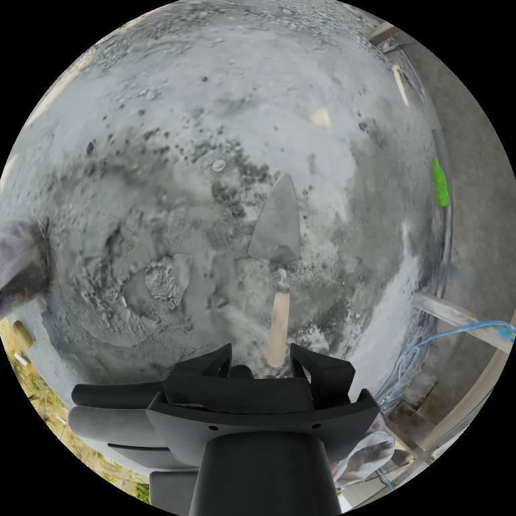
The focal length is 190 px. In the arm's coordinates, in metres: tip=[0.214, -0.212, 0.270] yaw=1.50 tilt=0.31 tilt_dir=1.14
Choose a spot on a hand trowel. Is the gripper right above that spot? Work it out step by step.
Hand trowel: pixel (274, 224)
Going straight down, the gripper lands at: (228, 277)
Offset right in the picture ≈ 0.091 m
Offset up in the picture ≈ 0.099 m
Picture right, in the arm's axes = (cos(yaw), sin(yaw)) = (cos(1.50), sin(1.50)) = (0.071, 0.997)
Picture up, in the arm's axes = (-sin(yaw), cos(yaw)) = (-0.997, 0.071)
Move = offset right * picture right + offset up * picture up = 0.091 * (0.071, 0.997) + 0.099 * (-0.997, 0.071) = (-0.092, 0.098) m
New position = tip + move = (0.214, -0.212) + (-0.092, 0.098) = (0.122, -0.114) m
Distance to move = sqrt((-0.092)^2 + 0.098^2) = 0.134 m
Lined up (within 0.02 m)? 0.134 >= 0.02, so no
